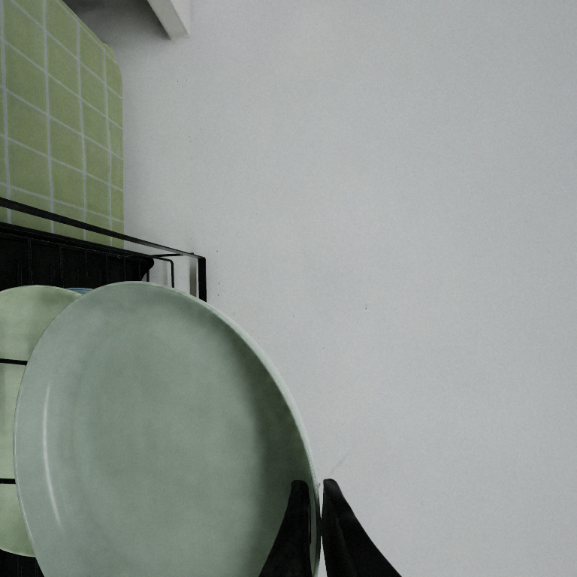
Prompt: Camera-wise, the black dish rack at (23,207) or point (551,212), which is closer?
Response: The black dish rack at (23,207)

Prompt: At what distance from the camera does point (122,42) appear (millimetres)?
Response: Roughly 444 millimetres

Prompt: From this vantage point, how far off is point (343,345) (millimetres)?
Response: Roughly 384 millimetres

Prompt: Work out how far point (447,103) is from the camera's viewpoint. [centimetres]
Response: Roughly 36.3 centimetres

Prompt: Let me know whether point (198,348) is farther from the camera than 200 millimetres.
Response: No

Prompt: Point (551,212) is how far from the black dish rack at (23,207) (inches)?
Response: Roughly 21.5 inches

